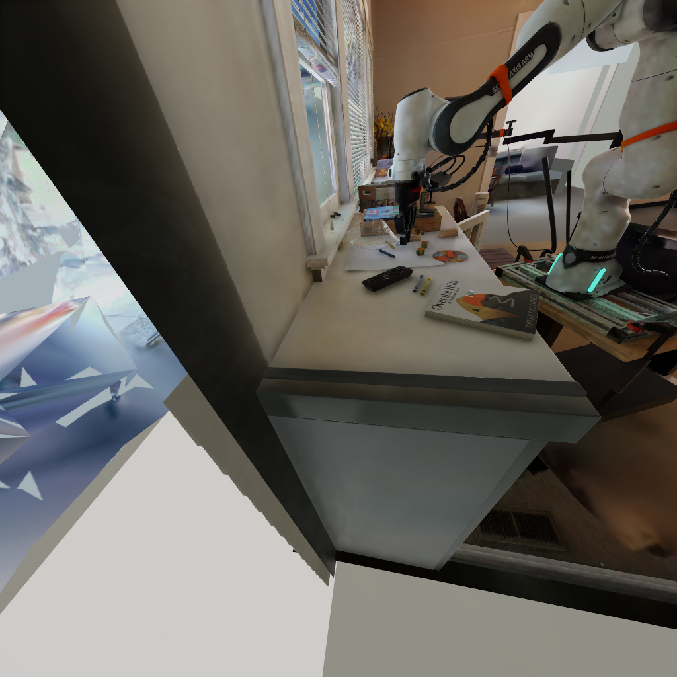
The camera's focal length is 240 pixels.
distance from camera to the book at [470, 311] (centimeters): 46.3
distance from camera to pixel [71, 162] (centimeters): 15.9
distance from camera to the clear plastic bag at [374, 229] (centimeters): 82.3
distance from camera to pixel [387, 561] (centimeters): 100.9
